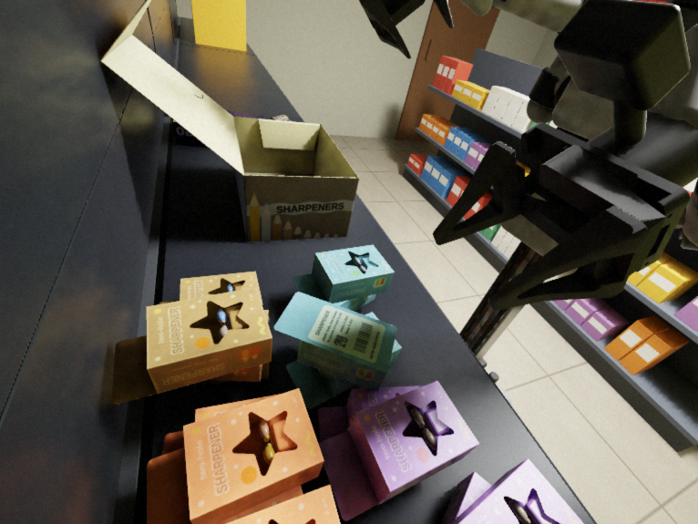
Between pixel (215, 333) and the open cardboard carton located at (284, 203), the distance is 21.7 cm.
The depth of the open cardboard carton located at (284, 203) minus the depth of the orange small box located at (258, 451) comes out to 19.9 cm.
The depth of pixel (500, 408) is 31.8 cm.
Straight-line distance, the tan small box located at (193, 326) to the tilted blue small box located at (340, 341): 11.8 cm.
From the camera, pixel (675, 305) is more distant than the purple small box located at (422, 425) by 128.6 cm.
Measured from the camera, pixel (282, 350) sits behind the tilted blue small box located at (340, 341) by 5.5 cm.
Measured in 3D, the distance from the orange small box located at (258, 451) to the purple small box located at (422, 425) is 11.9 cm.
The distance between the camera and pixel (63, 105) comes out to 19.1 cm.
